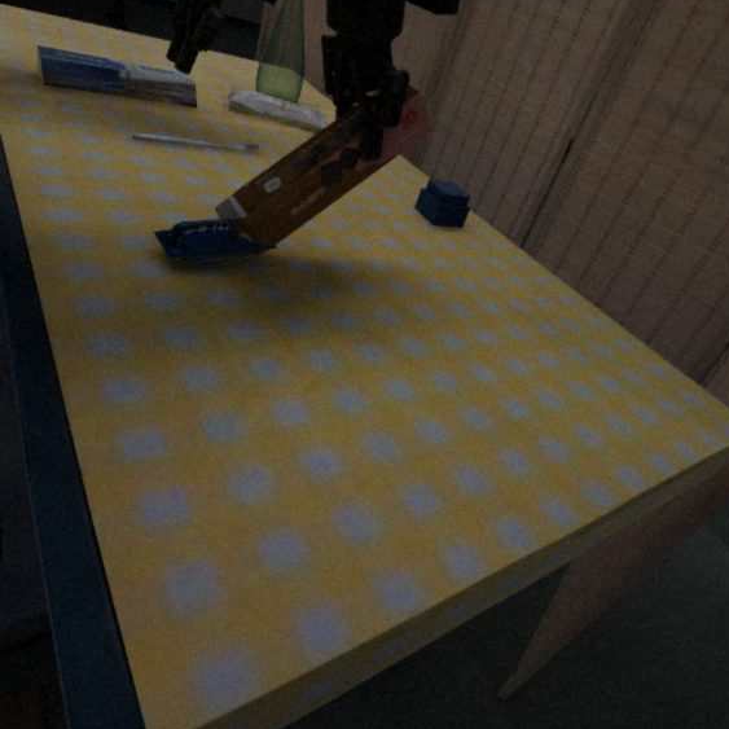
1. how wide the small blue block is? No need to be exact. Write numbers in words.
nine centimetres
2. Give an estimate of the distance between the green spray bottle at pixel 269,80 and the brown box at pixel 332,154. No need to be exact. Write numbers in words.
seventy centimetres
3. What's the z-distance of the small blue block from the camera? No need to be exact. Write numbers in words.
ninety centimetres
